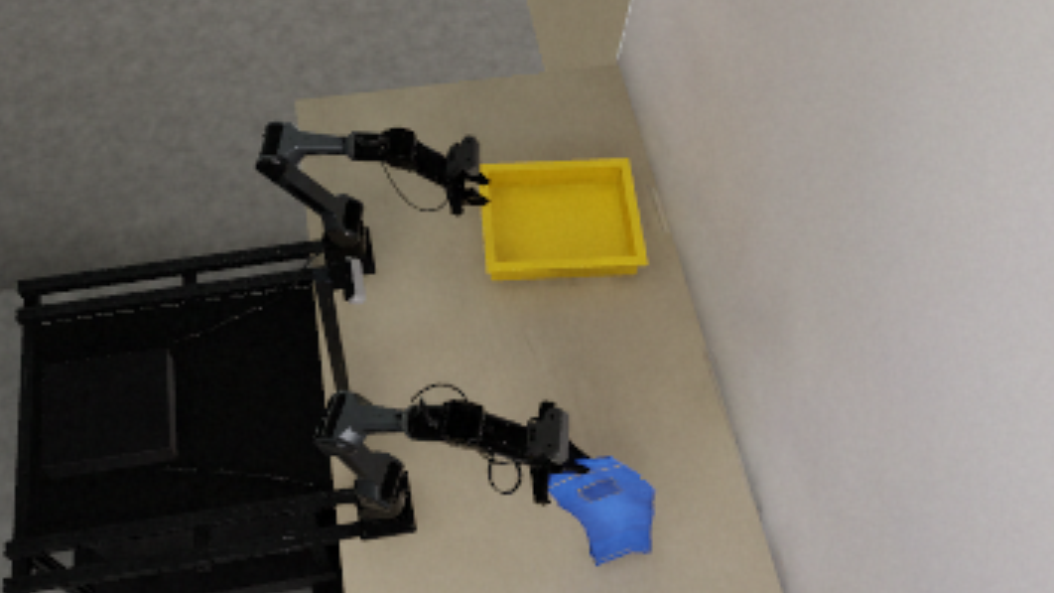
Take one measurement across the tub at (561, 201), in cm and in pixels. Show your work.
Actual span ≈ 36.3 cm
Edge pixels: (483, 222), (639, 215)
Apparent span = √((639 − 483)² + (222 − 215)²) = 156 px
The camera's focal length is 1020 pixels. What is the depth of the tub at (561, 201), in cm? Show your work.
Distance = focal length × actual span / apparent span = 1020 × 36.3 / 156 = 237.3 cm
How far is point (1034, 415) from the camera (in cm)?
120.0
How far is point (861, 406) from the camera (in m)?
1.616
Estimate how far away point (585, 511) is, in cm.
177.5
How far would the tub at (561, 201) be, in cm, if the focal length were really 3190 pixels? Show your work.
Distance = focal length × actual span / apparent span = 3190 × 36.3 / 156 = 742.3 cm
